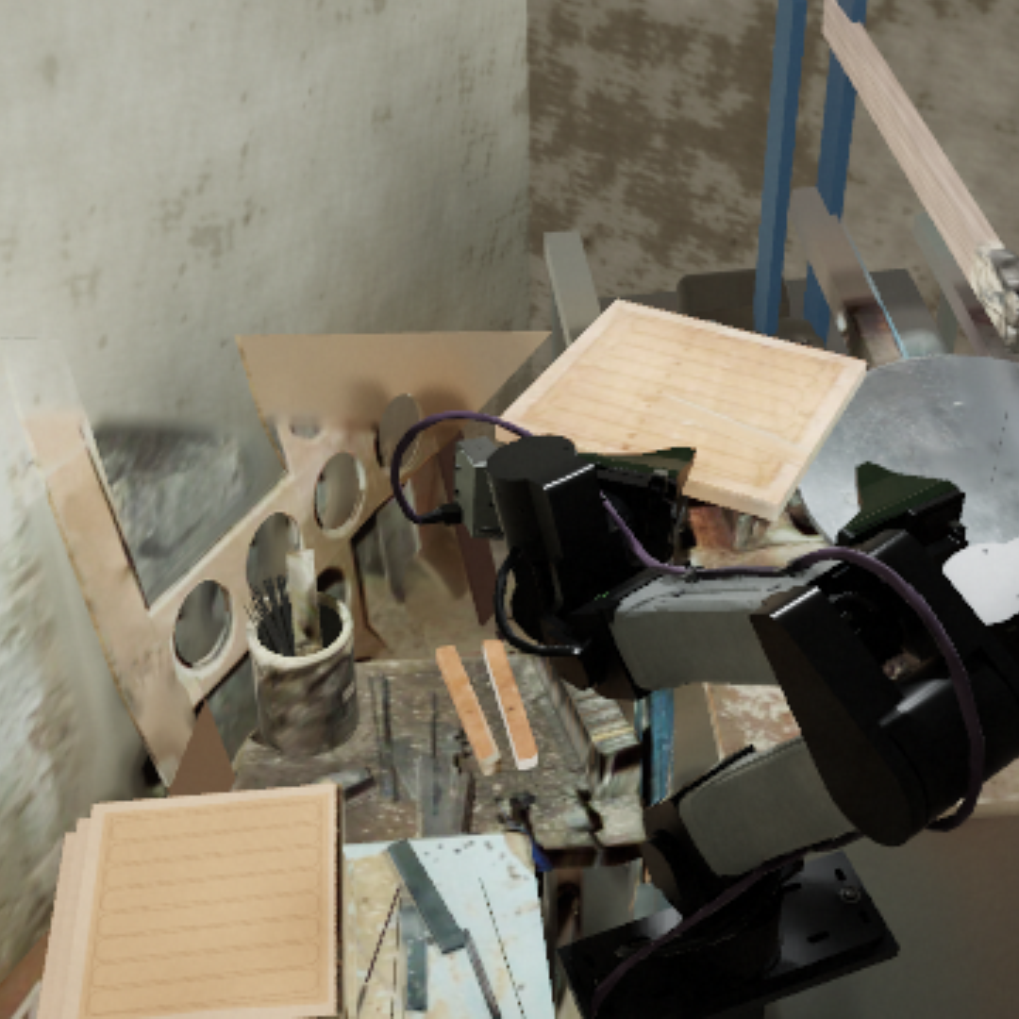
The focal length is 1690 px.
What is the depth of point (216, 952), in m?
1.369
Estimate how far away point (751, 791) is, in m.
0.922
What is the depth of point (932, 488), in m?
1.099
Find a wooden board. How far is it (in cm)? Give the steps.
Pixel: (660, 386)
Edges: (552, 363), (823, 442)
Apparent span = √((823 - 552)² + (442 - 363)²) = 282 px
True span ≈ 22.2 cm
Distance from the camera = focal length × true span / apparent span = 1690 × 22.2 / 282 = 133.0 cm
